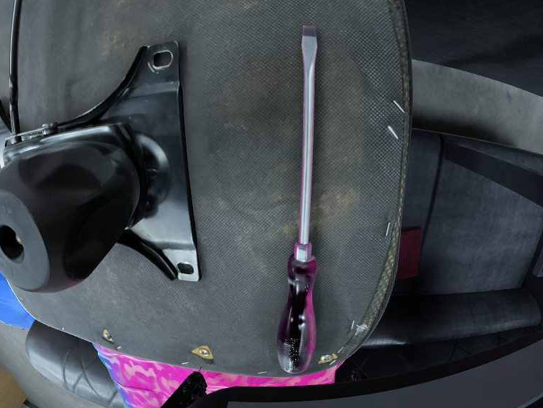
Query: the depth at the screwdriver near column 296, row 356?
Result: 18.6 centimeters
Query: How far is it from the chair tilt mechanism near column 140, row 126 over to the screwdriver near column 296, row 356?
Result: 19.7 centimeters
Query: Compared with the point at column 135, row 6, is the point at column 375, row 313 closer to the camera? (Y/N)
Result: N
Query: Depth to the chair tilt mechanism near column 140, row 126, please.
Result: 17.0 centimeters
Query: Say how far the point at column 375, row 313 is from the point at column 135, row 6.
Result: 28.8 centimeters
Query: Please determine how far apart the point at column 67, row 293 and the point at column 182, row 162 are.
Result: 22.2 centimeters
